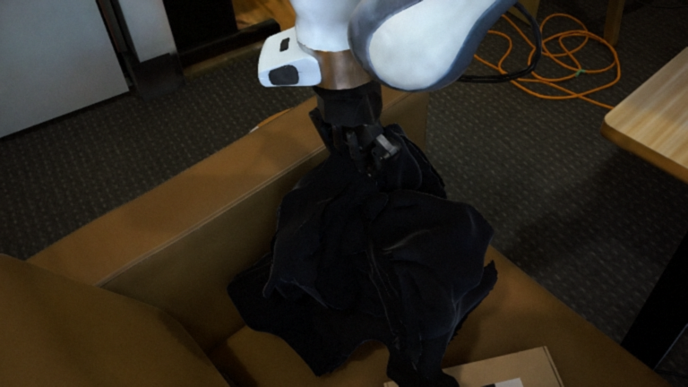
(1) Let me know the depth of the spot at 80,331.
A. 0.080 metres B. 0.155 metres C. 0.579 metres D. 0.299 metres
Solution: C
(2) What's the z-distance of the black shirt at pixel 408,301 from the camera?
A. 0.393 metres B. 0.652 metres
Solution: B
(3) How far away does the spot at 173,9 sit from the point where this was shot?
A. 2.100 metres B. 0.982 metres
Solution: A
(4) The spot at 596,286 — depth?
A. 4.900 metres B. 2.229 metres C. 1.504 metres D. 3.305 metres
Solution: C
